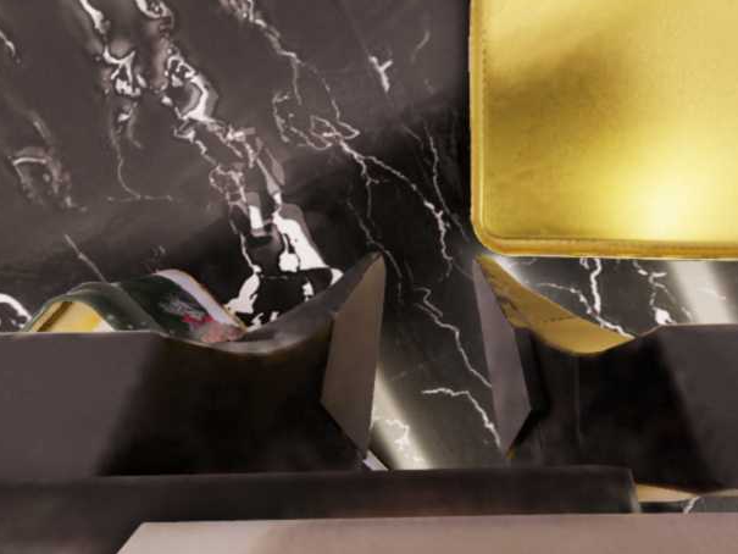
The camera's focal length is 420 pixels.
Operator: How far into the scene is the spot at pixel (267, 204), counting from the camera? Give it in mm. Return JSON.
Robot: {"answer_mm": 195}
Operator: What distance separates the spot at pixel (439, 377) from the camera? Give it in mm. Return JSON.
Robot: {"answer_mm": 194}
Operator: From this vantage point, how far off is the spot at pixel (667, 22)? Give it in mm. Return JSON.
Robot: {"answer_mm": 156}
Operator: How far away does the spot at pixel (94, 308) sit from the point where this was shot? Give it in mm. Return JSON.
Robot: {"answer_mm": 151}
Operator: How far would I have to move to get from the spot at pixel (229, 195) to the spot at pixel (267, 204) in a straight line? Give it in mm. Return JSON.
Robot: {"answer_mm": 17}
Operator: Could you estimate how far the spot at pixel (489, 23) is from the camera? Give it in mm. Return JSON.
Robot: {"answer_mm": 167}
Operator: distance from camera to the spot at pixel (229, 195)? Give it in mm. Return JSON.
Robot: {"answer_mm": 198}
